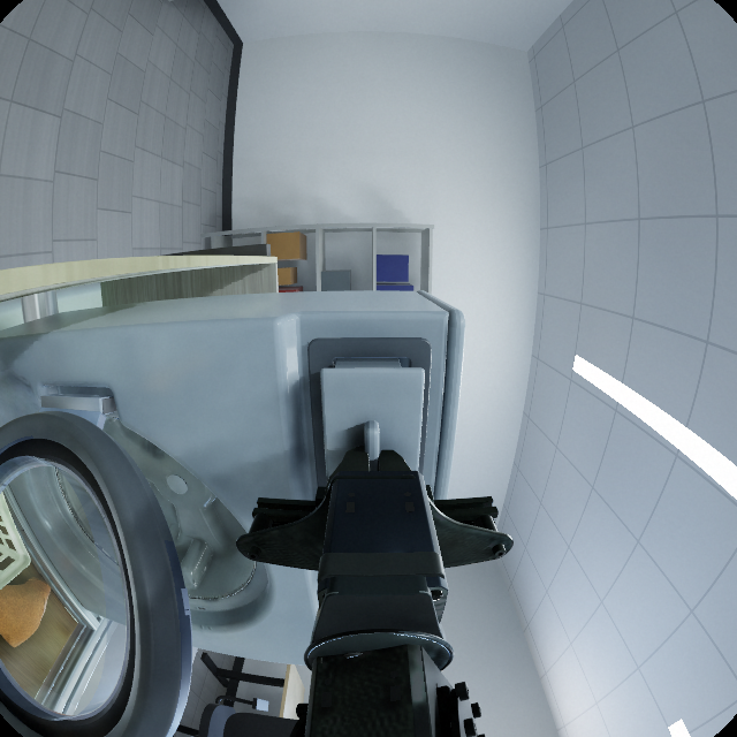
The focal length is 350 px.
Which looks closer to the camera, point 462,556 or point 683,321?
point 462,556

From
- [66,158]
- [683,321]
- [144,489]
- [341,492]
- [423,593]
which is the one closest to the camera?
[423,593]

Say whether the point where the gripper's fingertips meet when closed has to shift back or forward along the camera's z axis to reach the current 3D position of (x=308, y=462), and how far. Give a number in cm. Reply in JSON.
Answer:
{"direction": "forward", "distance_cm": 4.0}

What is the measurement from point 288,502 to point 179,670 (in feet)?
0.340

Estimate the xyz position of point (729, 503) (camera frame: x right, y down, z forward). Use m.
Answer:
(1.622, 0.608, 0.867)

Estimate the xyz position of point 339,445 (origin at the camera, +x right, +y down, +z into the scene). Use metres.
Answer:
(-0.015, 0.039, 0.173)

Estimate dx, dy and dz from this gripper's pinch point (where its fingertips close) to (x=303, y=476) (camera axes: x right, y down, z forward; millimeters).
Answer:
(-43, 21, 37)

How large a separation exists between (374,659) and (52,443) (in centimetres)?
23.6

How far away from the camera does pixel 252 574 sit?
0.884ft

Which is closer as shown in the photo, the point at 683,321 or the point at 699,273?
the point at 699,273

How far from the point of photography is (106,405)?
0.184m

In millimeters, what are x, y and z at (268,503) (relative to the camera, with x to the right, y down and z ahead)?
(-41, 56, 133)

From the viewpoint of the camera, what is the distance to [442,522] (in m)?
0.107

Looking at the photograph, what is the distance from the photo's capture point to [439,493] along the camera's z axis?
0.725 ft

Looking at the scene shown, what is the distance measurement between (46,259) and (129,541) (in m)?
1.528

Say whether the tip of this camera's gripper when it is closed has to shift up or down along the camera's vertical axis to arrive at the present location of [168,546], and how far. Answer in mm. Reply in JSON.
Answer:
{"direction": "down", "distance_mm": 41}

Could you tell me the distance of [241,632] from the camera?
0.852 feet

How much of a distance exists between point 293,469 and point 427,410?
8.7 cm

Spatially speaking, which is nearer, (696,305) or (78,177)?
(78,177)

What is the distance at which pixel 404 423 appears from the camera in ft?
0.556

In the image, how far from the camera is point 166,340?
0.563 ft

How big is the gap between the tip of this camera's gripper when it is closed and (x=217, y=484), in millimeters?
106

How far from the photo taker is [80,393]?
7.92 inches

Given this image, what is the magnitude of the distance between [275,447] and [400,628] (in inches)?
5.57

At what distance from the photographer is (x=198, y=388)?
18.0 cm

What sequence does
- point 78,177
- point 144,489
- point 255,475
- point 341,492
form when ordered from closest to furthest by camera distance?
point 341,492
point 144,489
point 255,475
point 78,177

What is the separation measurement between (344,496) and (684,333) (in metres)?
2.008
